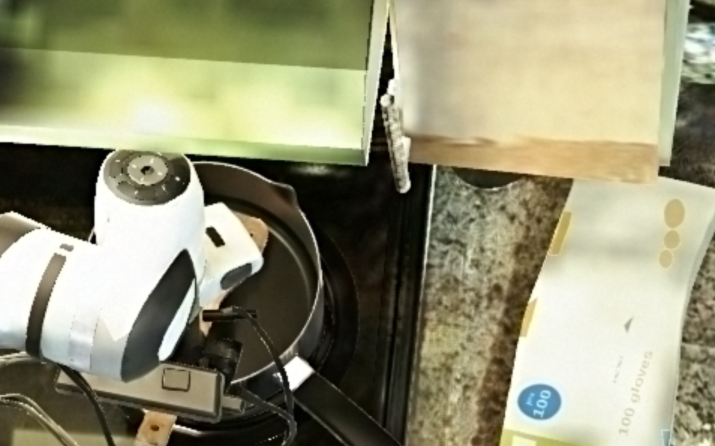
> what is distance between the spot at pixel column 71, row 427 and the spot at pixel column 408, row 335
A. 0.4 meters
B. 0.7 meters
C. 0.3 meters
C
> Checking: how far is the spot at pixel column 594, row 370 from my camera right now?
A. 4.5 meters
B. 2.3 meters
A
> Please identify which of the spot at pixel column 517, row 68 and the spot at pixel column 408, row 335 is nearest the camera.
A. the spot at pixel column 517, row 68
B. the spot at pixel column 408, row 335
A
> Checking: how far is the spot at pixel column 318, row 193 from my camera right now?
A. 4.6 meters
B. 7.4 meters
A
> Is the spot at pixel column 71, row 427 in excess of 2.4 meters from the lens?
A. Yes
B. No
A
